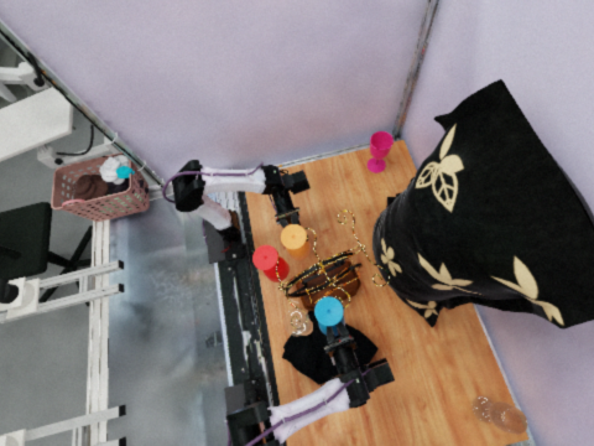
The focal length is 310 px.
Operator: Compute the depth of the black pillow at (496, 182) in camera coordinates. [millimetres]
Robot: 559 millimeters
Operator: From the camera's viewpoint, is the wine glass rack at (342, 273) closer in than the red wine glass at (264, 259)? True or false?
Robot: False
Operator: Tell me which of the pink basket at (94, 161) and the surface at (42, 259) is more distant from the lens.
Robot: The surface at (42, 259)
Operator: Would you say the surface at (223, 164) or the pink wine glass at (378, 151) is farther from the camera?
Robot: The surface at (223, 164)
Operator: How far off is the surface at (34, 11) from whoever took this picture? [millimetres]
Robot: 706 millimeters
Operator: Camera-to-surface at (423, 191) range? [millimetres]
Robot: 675 millimeters
